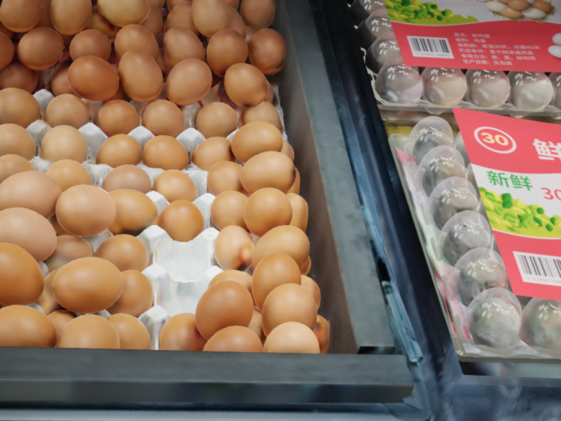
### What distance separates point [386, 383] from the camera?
0.676 m

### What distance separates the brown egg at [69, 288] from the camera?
0.734 m

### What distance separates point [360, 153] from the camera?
0.884 m

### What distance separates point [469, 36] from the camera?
0.999 m

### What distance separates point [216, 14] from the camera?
1.016 m

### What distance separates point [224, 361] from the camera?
0.666 m

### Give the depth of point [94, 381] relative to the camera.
0.638 m

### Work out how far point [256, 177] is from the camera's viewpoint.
0.876 m

